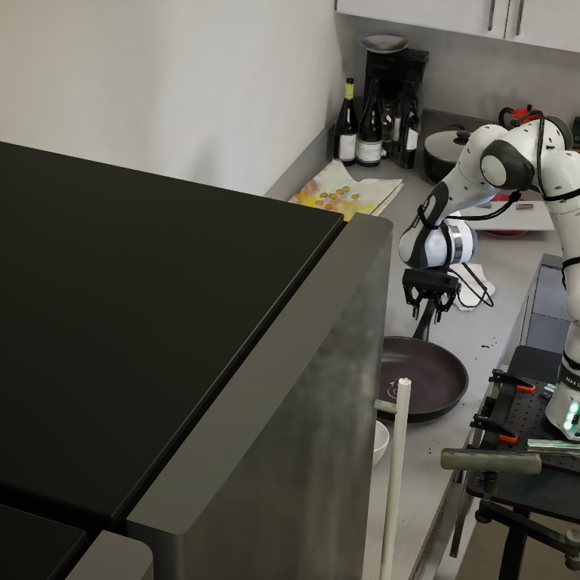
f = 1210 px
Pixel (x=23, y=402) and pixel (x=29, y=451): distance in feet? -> In the real scene, pixel (x=23, y=402) and pixel (x=29, y=451) are separated by 0.3 feet, point to point.
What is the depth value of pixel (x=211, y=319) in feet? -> The distance from the camera to pixel (x=211, y=319) comes out to 5.2 feet.
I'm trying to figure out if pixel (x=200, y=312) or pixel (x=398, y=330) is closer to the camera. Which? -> Between pixel (x=200, y=312) and pixel (x=398, y=330), the one more in the foreground is pixel (x=200, y=312).
